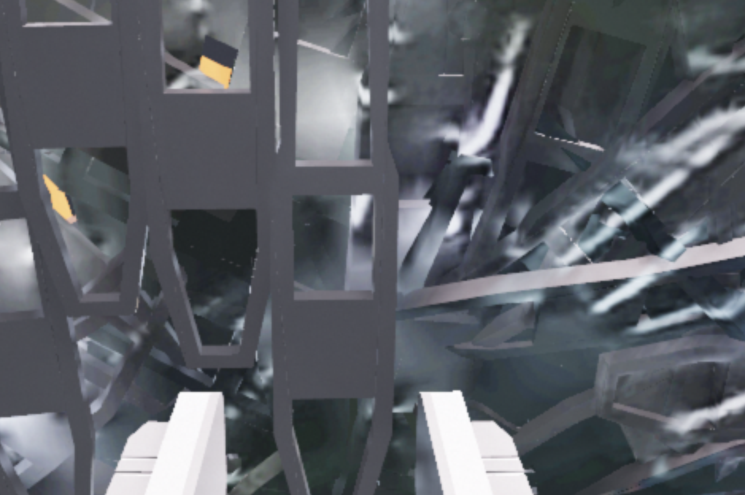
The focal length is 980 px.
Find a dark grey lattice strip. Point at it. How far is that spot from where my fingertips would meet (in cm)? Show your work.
Where the fingertips would meet: at (319, 460), depth ≈ 16.1 cm
Dark grey lattice strip: at (88, 80), depth ≈ 15.8 cm
Forward = object depth - fingertip depth = 15.8 - 16.1 = -0.3 cm
Right of the fingertips ≈ -3.7 cm
Down from the fingertips ≈ -6.2 cm
Total distance = √(forward² + right² + down²) = √((-0.3)² + (-3.7)² + (-6.2)²) = 7.2 cm
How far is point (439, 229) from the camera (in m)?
0.18
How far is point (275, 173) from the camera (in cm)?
16.5
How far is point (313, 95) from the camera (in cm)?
17.2
